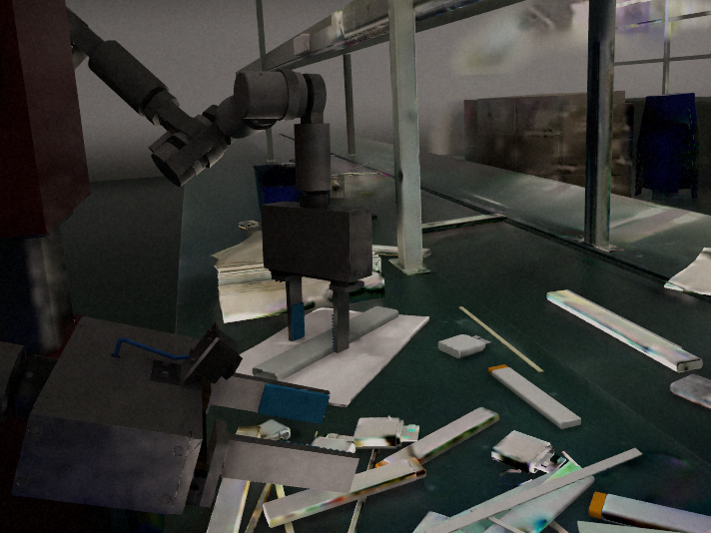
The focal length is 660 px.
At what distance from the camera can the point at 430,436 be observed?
0.618 metres

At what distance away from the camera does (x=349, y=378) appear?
0.757 metres

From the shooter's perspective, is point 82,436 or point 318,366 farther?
point 318,366

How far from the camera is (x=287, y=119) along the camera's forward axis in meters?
0.755

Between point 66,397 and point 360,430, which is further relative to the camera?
point 360,430

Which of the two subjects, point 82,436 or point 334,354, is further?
point 334,354

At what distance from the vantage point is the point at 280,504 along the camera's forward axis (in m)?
0.526

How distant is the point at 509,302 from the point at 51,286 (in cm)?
63.8

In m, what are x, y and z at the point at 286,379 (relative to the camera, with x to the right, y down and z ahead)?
(-0.080, 0.130, 0.763)

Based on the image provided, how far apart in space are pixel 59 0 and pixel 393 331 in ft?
1.917

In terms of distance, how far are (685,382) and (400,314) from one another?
382 millimetres

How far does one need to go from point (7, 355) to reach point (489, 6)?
1.441 meters

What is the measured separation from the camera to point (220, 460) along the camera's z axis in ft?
1.138

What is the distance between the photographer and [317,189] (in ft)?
2.550

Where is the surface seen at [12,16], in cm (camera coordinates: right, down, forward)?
(-29.7, -21.7, 55.0)

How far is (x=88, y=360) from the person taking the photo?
0.384 meters

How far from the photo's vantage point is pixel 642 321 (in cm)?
90.2
